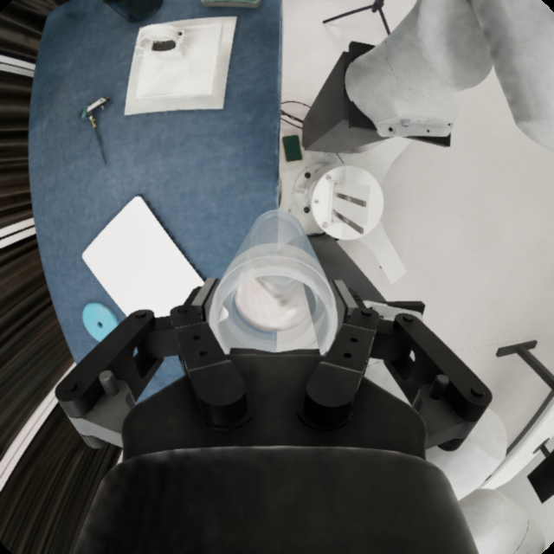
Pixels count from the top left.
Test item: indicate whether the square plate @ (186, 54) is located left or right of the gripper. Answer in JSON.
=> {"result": "left"}
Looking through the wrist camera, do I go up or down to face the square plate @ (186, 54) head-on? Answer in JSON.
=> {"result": "up"}
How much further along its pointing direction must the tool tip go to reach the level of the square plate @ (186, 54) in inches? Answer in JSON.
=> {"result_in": 11.5}
